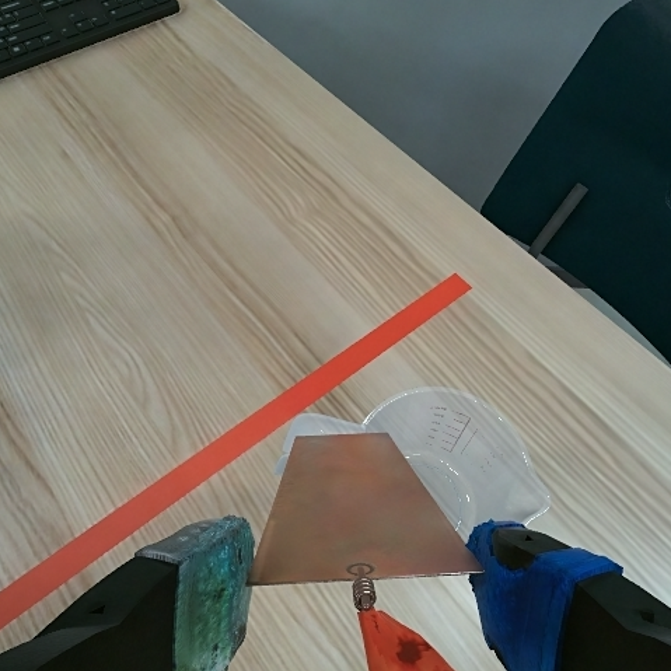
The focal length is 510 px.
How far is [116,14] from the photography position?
595 mm

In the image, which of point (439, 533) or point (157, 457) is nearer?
point (439, 533)

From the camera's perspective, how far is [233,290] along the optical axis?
1.387 ft

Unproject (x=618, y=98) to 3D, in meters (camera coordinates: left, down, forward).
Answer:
(-0.319, -0.266, 0.577)

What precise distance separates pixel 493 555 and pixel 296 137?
1.591ft

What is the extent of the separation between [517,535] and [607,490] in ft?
0.97

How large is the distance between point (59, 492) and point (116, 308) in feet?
0.47

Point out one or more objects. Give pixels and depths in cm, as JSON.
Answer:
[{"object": "metal sheet", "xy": [385, 524], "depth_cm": 12.1}]

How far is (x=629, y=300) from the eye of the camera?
0.66 m

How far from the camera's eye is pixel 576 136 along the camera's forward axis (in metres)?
0.63

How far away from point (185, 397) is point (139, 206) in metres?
0.20

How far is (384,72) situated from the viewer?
0.87 meters

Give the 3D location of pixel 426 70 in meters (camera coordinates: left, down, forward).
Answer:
(-0.151, -0.439, 0.857)

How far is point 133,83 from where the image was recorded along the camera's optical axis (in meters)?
0.56

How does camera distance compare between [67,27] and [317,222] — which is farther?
[67,27]

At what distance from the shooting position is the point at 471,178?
1049mm

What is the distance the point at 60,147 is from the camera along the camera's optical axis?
1.670ft

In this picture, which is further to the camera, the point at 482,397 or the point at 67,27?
the point at 67,27
